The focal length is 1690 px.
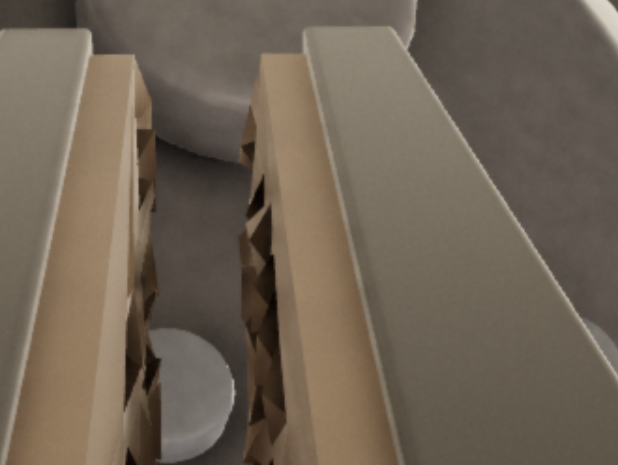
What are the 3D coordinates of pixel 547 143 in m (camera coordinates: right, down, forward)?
(0.022, -0.008, 0.155)

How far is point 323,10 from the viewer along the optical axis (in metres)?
0.145

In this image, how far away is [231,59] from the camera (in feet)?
0.460

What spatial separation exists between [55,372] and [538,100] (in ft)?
0.383

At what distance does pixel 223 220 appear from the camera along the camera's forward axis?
143 millimetres

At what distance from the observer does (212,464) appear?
0.130 m

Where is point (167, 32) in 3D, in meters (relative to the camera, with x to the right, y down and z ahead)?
(-0.012, -0.017, 0.140)

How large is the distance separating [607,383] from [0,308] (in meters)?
0.017

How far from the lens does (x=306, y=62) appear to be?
0.073 metres

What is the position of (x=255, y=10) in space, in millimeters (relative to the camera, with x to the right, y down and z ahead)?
(-5, -19, 144)

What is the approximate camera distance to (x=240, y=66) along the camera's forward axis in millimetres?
140

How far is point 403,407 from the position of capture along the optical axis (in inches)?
1.69

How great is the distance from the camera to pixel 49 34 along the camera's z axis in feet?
0.243

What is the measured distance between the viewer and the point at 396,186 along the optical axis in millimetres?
57
